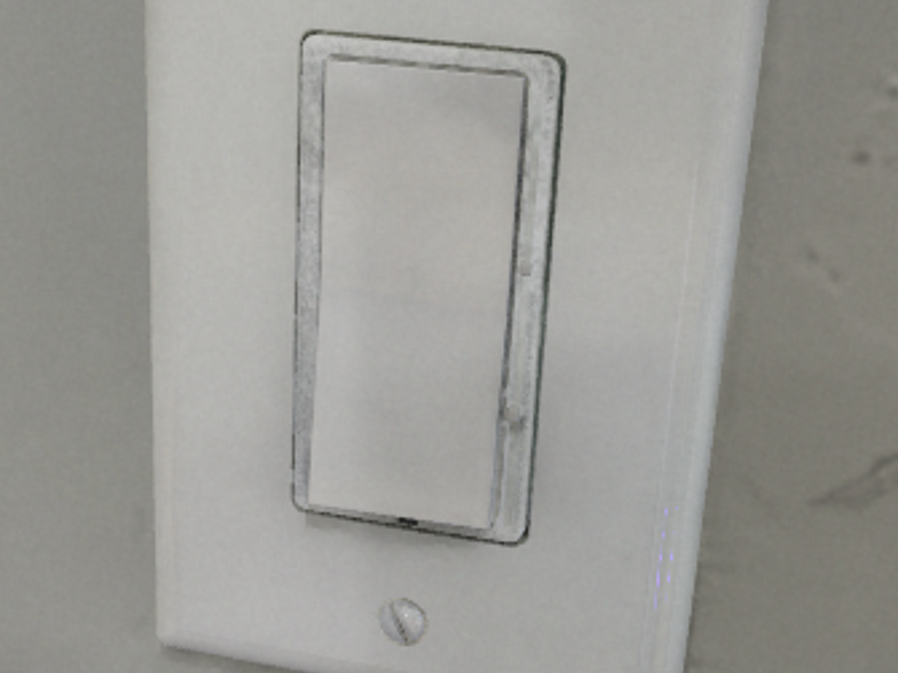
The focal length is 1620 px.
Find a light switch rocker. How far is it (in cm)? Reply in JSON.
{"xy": [381, 191], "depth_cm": 20.9}
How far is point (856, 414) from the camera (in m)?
0.213
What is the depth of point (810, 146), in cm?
20.2
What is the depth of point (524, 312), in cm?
21.1
